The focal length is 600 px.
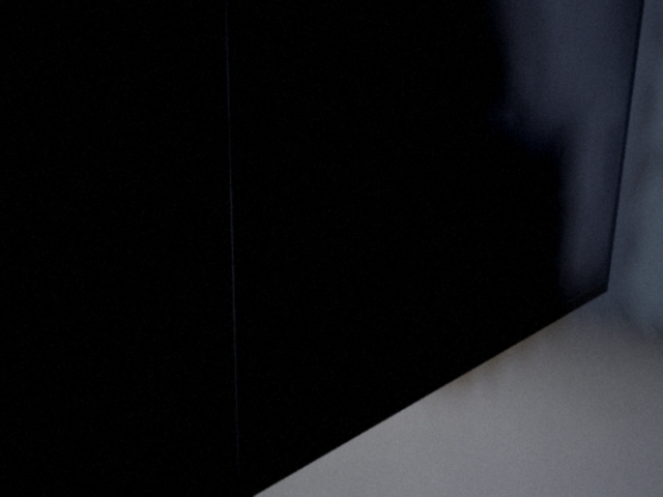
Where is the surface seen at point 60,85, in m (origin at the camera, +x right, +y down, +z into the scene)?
(-0.750, -0.452, 1.667)

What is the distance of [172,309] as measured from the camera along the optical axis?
2061mm

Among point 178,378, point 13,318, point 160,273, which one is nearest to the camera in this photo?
point 13,318

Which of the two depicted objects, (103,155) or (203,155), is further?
(203,155)

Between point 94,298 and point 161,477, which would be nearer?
point 94,298

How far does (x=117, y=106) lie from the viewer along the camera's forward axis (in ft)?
5.89

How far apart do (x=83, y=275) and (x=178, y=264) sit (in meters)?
0.33

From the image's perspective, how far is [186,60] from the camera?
1.94 meters

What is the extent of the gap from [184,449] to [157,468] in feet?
0.38

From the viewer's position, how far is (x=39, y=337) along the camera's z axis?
68.78 inches

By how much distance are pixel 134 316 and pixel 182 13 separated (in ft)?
3.21

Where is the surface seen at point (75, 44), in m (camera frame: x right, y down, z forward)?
(-0.713, -0.569, 1.676)

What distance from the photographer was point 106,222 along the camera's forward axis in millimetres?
1833

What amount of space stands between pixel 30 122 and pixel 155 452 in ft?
3.88

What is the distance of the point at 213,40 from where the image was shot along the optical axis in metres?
2.00

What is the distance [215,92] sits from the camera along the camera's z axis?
6.683 ft

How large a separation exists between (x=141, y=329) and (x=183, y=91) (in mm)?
791

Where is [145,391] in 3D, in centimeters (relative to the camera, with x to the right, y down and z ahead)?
(-63.0, 48.6, 204.0)

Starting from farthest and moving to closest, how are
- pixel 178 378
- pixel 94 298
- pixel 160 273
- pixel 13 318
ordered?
pixel 178 378
pixel 160 273
pixel 94 298
pixel 13 318

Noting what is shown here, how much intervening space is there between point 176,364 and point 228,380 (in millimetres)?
258

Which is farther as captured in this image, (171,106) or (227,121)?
(227,121)

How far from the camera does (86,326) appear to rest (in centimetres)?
184.6

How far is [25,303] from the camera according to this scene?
170.1 centimetres
